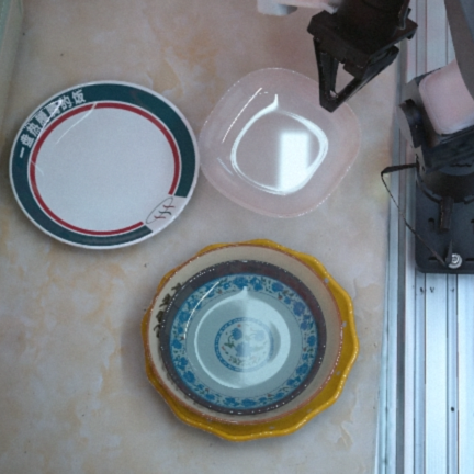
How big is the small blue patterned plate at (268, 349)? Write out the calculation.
Real size ~ 15.0 cm
Edge pixels: (159, 337), (326, 337)
Size in pixels = 326 - 159 = 167 px
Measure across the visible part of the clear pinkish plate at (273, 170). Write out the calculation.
Real size ~ 13.9 cm
Edge pixels: (218, 101), (337, 186)
Size in pixels = sqrt((337 - 218)**2 + (186 - 101)**2) = 146 px
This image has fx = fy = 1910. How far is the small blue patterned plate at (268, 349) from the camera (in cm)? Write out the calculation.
Distance from the camera = focal length * real size / size in pixels = 1910 * 15.0 / 167 = 171.6 cm
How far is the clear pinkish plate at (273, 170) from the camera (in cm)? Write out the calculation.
Distance from the camera = focal length * real size / size in pixels = 1910 * 13.9 / 146 = 181.8 cm
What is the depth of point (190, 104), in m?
1.858
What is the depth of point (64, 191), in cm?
180.8
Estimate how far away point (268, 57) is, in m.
1.883
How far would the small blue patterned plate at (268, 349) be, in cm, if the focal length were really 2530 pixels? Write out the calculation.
Distance from the camera = focal length * real size / size in pixels = 2530 * 15.0 / 167 = 227.2 cm
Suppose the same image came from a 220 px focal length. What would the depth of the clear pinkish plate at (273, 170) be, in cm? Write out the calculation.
Distance from the camera = focal length * real size / size in pixels = 220 * 13.9 / 146 = 20.9 cm
